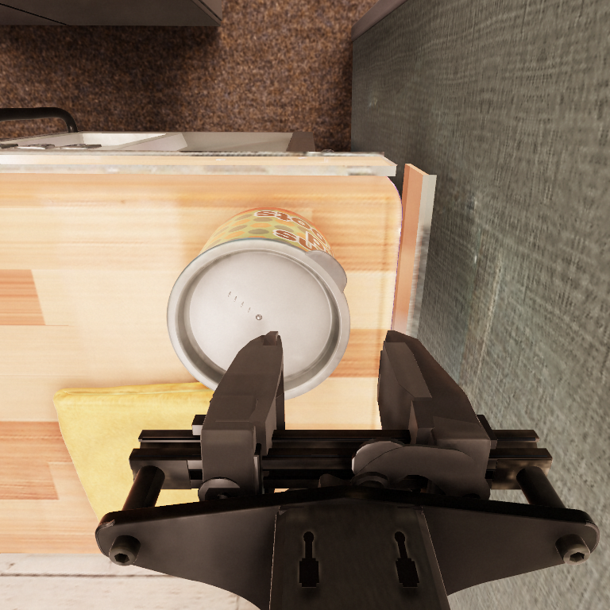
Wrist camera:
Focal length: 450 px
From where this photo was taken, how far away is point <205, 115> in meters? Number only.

0.672

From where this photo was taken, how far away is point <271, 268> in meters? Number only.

0.159

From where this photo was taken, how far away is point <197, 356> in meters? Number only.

0.172

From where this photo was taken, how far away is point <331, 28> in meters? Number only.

0.625

